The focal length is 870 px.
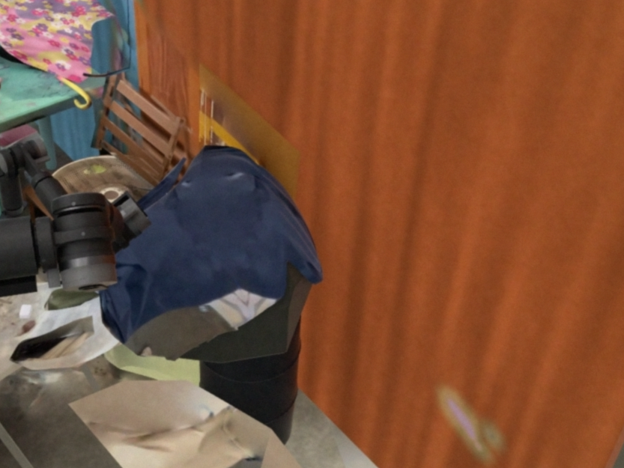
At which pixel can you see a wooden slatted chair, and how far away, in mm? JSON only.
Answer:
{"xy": [156, 140], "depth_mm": 2712}

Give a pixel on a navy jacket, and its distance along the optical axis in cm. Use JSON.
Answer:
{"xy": [201, 277], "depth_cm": 197.2}

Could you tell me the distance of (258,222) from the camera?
2.04 metres

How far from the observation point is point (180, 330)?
191.8 cm

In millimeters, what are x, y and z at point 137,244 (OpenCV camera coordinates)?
(-406, 24, 2020)

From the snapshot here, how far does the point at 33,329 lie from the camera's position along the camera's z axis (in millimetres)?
2216

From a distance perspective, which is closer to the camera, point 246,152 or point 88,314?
point 88,314

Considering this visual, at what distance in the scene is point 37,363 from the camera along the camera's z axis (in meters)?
2.10

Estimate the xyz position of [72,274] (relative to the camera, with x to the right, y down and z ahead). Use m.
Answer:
(-0.406, 0.068, 1.470)

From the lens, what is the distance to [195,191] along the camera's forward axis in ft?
6.76

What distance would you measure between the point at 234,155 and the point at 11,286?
832mm

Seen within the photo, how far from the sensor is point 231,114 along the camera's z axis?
2391 millimetres

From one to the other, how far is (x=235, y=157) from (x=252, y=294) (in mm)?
402

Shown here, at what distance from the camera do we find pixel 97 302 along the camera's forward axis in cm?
216.2

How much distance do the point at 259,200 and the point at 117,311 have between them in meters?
0.42

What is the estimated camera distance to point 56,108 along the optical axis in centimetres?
280.0

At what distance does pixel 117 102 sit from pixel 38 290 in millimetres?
776

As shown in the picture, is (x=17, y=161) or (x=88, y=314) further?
(x=88, y=314)

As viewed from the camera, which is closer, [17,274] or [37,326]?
[17,274]
